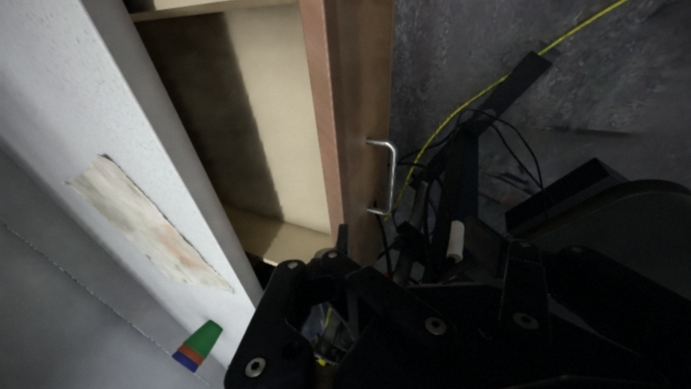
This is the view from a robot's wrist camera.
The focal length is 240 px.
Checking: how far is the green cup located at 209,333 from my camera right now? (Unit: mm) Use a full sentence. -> The estimated depth of the green cup located at 209,333 from the camera is 662 millimeters.
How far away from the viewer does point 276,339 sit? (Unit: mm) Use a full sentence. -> From the viewpoint of this photo, point 276,339 is 71 millimeters away.
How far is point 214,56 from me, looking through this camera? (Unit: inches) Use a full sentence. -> The camera is separated from point 214,56 by 13.8 inches.
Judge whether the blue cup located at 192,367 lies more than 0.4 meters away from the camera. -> yes
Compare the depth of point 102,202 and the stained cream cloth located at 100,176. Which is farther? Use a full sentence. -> For point 102,202 versus the stained cream cloth located at 100,176, the deeper object is point 102,202.
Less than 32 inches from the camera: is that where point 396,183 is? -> no
